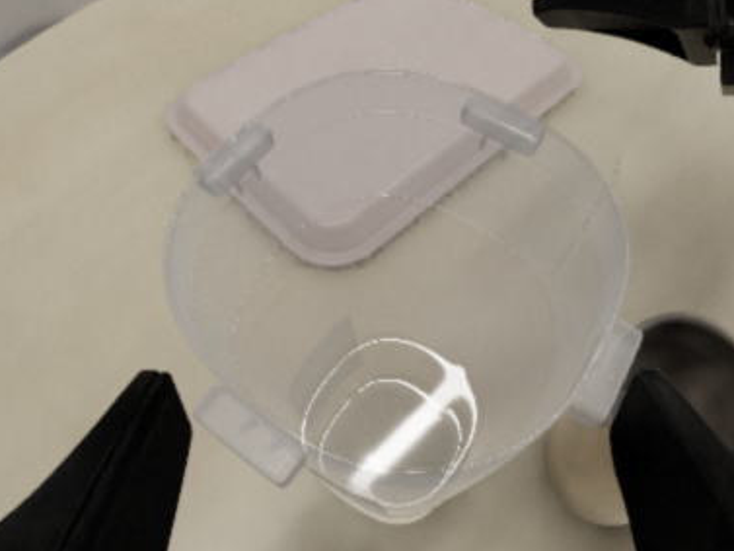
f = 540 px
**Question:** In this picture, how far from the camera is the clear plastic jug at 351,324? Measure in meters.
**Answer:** 0.201 m.

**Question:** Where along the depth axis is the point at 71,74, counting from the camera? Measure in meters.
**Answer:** 0.384 m.

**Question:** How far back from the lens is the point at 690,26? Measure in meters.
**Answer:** 0.139 m.

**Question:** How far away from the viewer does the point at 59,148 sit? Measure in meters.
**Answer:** 0.339 m.

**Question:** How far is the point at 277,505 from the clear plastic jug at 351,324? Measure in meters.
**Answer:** 0.092 m.

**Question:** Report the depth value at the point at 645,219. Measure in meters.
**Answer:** 0.293 m.

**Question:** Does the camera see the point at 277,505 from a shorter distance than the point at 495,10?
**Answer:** Yes.

